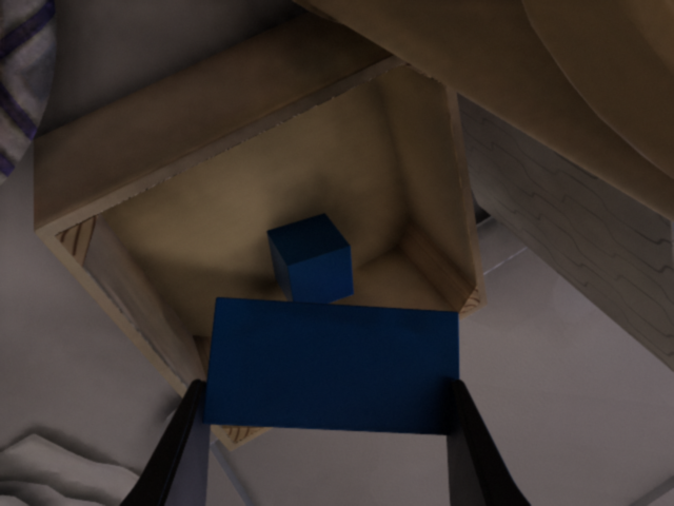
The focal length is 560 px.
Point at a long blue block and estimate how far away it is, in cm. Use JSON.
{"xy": [396, 362], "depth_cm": 13.0}
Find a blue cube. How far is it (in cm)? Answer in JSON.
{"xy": [311, 257], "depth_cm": 23.2}
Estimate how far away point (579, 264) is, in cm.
22.2
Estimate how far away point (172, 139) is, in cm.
16.3
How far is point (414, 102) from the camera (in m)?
0.205
